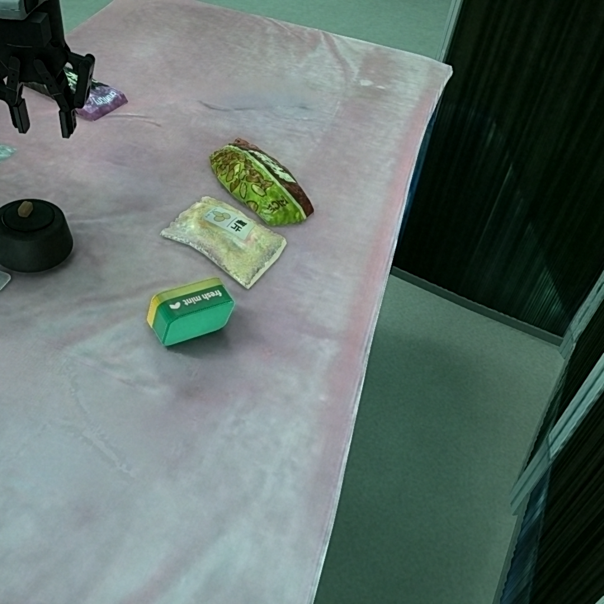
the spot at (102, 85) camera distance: 116.2 cm
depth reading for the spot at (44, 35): 68.9 cm
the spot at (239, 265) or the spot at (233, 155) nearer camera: the spot at (239, 265)
